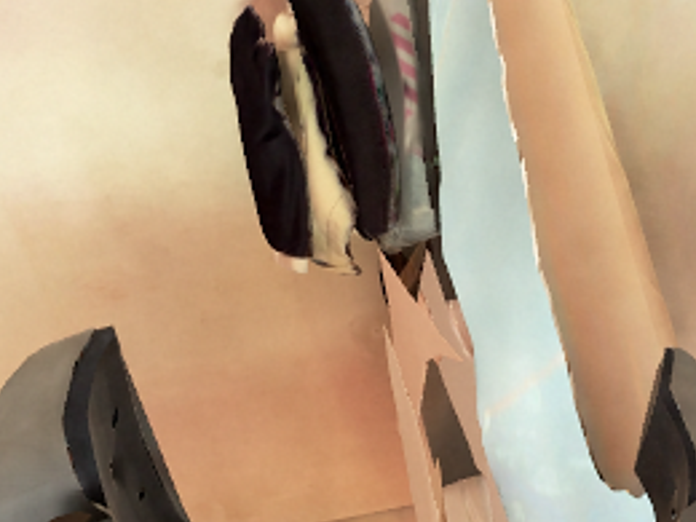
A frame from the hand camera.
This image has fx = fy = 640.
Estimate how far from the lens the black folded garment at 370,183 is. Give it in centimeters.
Close to 54.2 centimeters.
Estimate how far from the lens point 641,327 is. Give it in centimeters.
Close to 17.4 centimeters.
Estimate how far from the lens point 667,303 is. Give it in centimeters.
Close to 24.6 centimeters.
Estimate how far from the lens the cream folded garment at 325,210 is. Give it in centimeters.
Close to 59.5 centimeters.
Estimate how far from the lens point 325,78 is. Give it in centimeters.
Close to 59.6 centimeters.
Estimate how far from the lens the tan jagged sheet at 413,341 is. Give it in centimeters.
Close to 59.4 centimeters.
